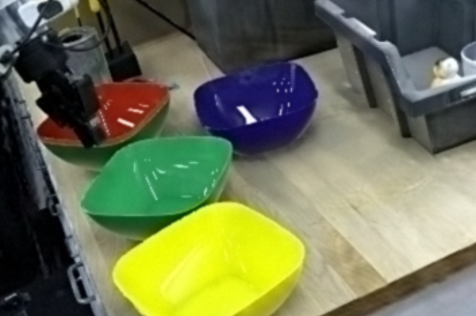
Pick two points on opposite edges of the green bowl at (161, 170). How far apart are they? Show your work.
True size ≈ 23.6 cm
Edge pixels: (89, 217), (231, 143)
Size in pixels = √((231 - 89)² + (217 - 143)²) = 160 px
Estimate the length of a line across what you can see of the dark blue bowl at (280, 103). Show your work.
True size ≈ 19.4 cm
Edge pixels: (201, 124), (317, 95)
Size in pixels = √((317 - 201)² + (124 - 95)²) = 120 px
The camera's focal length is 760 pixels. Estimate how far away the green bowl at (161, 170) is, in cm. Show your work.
Distance = focal length × true size / size in pixels = 760 × 23.6 / 160 = 112.1 cm
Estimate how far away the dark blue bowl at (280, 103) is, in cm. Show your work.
Distance = focal length × true size / size in pixels = 760 × 19.4 / 120 = 122.9 cm
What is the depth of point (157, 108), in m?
1.27
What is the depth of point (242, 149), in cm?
121.0
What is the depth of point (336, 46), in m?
1.54
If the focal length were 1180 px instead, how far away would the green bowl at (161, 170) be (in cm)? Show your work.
Distance = focal length × true size / size in pixels = 1180 × 23.6 / 160 = 174.1 cm
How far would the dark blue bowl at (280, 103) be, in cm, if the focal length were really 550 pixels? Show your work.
Distance = focal length × true size / size in pixels = 550 × 19.4 / 120 = 88.9 cm
